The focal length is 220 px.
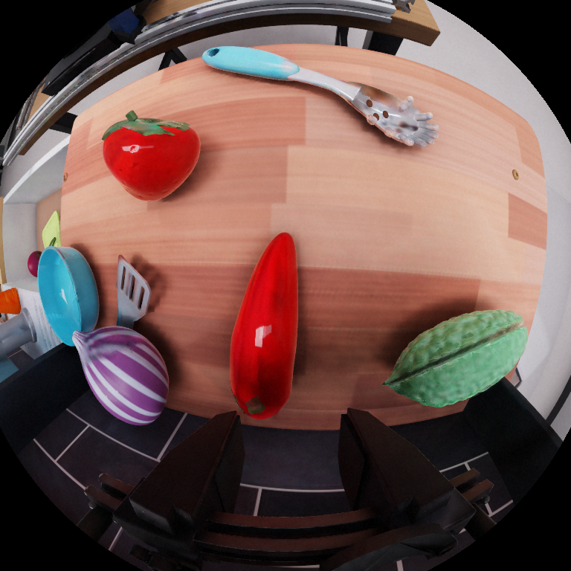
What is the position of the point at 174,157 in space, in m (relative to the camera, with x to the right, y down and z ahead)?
(-0.042, -0.048, 0.066)

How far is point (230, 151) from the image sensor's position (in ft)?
0.297

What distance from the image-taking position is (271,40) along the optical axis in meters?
0.439

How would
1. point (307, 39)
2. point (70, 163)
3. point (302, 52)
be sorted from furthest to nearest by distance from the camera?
point (307, 39) → point (70, 163) → point (302, 52)

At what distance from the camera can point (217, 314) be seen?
11.0cm

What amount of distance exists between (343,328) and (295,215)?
0.060m

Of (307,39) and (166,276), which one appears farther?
(307,39)

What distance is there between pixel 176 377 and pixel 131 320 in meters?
0.047

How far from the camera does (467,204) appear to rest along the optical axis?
0.279 feet

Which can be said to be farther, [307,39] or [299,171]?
[307,39]

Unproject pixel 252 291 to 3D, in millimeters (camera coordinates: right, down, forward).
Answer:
(-13, 2, 84)

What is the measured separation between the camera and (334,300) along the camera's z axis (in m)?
0.104

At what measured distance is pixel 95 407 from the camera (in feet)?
0.362

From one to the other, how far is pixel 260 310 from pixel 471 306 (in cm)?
12.1

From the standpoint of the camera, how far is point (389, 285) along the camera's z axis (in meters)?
0.100

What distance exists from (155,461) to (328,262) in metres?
0.153

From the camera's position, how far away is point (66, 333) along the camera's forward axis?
0.109 metres

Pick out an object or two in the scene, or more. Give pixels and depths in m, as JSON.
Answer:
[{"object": "spatula", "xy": [133, 314], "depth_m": 0.110}, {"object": "red chili pepper", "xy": [269, 336], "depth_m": 0.081}, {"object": "red strawberry", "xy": [137, 149], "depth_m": 0.055}, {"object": "blue bowl", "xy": [60, 279], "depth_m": 0.114}, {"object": "pasta spoon", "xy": [400, 125], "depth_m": 0.076}, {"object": "green bitter melon", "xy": [487, 341], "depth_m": 0.062}]
